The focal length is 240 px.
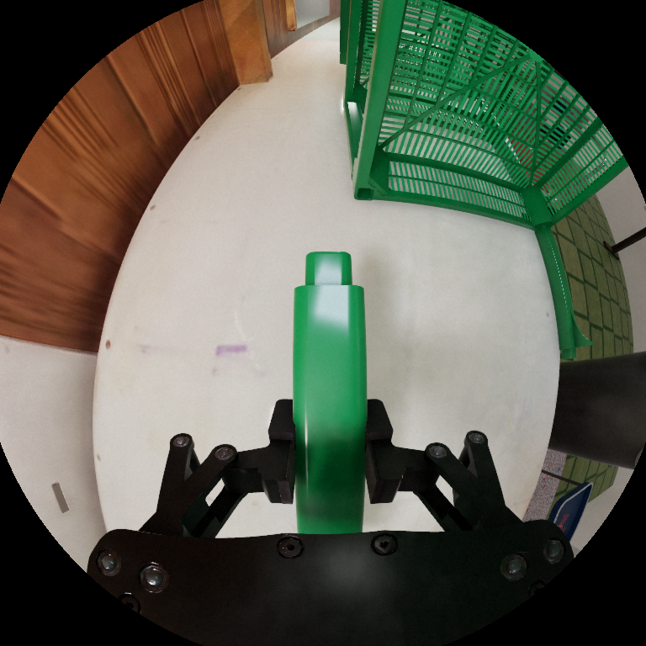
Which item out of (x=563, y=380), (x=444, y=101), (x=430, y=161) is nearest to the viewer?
(x=444, y=101)

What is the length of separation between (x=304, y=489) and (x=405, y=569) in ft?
0.15

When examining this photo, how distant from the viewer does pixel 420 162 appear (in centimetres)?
21.1

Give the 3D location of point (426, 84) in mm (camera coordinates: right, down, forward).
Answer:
(87, -202, 113)

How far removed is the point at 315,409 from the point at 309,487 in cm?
2.6

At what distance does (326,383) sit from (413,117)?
39.8 centimetres

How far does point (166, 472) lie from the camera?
4.2 cm

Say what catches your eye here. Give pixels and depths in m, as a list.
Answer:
- green elongated block (336, 352): 0.069 m
- green plastic organizer (374, 158): 0.191 m

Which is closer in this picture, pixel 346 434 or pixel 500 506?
pixel 500 506

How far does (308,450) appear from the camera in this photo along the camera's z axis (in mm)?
63

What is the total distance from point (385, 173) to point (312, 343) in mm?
220

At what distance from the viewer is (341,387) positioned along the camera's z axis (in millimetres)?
67

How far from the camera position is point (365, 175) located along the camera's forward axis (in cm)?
18.2

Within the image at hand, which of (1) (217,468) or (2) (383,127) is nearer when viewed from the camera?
(1) (217,468)

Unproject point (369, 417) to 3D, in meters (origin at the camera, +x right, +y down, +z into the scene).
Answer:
(0.015, 0.030, 0.069)

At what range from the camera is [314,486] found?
6.0cm

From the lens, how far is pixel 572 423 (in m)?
0.19

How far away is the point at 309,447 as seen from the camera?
6.3 centimetres
